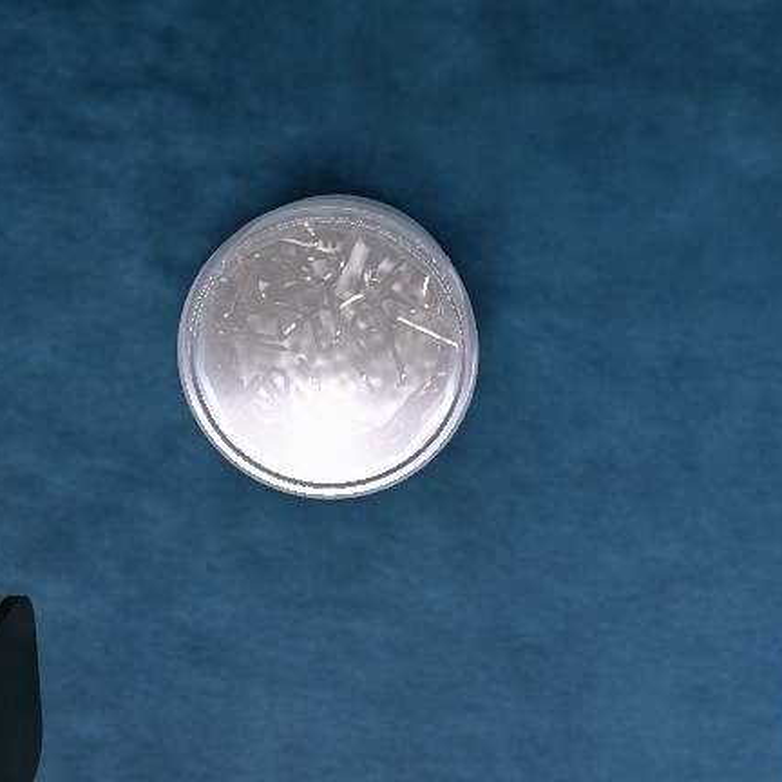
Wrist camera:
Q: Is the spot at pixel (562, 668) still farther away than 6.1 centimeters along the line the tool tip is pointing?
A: Yes
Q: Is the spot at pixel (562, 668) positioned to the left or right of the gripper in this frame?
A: Right
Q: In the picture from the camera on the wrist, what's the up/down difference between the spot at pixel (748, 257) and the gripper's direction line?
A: Up: 2.6 centimeters
